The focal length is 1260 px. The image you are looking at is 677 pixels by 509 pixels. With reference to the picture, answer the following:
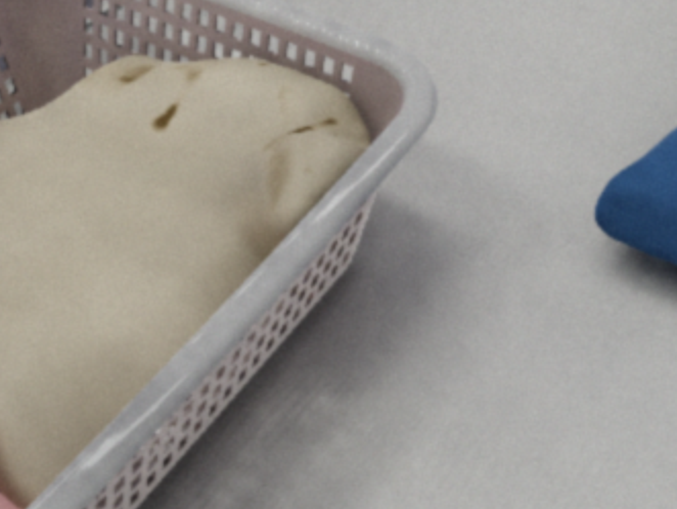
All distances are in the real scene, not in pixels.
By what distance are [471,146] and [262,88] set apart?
147mm

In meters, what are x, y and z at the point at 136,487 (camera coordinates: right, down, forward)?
(-0.079, 0.091, 0.494)

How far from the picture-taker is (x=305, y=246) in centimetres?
47.8

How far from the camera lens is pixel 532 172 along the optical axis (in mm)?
659

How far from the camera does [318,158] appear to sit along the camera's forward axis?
1.722ft

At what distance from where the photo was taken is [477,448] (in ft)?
1.769

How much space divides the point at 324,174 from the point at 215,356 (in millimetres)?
108

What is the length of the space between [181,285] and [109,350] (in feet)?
0.134

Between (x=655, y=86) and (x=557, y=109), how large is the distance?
0.060 m

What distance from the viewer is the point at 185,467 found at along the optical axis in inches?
21.08

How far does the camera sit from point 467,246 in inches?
24.52

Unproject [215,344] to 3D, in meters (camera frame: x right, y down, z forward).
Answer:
(-0.043, 0.032, 0.446)

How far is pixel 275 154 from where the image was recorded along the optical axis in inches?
21.10

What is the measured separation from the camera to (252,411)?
0.555m

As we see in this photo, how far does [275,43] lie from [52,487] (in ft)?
1.301

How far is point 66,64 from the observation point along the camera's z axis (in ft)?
2.203

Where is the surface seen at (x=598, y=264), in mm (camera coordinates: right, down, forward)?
(126, 5, 612)
